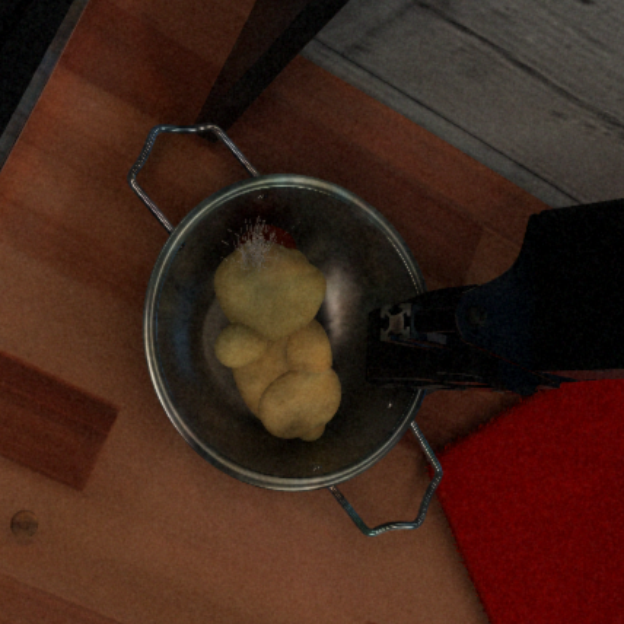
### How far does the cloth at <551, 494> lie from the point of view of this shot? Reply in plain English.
The z-distance from the camera to the cloth at <551, 494> is 38.0 centimetres.

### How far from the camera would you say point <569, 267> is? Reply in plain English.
Point <569, 267> is at a depth of 29.1 centimetres.

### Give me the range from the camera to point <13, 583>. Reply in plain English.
The camera is separated from point <13, 583> by 30.6 centimetres.

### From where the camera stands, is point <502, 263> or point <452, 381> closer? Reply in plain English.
Of point <452, 381> and point <502, 263>, the one nearer the lens is point <452, 381>.

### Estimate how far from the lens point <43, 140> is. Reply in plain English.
Point <43, 140> lies at roughly 32.4 centimetres from the camera.

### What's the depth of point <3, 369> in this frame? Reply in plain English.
The z-distance from the camera to point <3, 369> is 31.1 centimetres.

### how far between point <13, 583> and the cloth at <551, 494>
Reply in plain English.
The distance from point <13, 583> to the cloth at <551, 494> is 18.9 centimetres.

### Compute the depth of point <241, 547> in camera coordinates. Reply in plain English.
The camera is separated from point <241, 547> by 33.6 centimetres.

